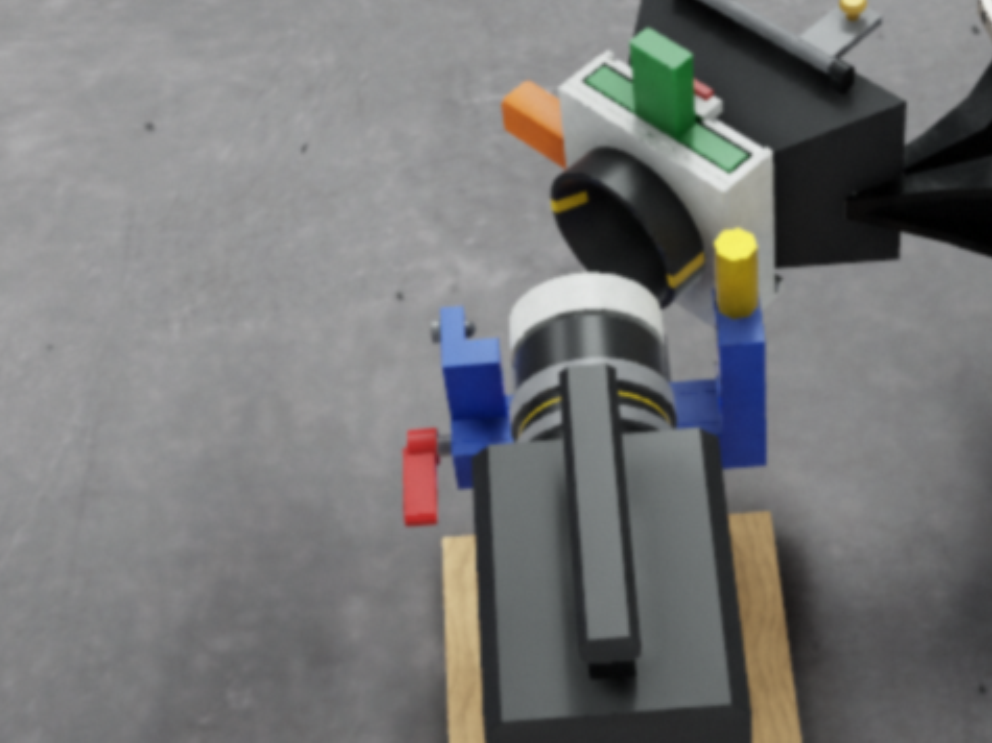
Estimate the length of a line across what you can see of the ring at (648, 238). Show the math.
Physical size ≈ 6.1 cm
Edge pixels: (568, 168), (687, 287)
Size in the image = sqrt((687 - 568)^2 + (287 - 168)^2) = 168 px
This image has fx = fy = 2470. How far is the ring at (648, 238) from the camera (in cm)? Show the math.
Distance = focal length * physical size / size in the image = 2470 * 6.1 / 168 = 89.7 cm
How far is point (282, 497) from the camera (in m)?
1.030
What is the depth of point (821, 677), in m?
0.951
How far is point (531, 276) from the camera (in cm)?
109.0
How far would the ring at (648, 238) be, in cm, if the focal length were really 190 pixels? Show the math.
Distance = focal length * physical size / size in the image = 190 * 6.1 / 168 = 6.9 cm
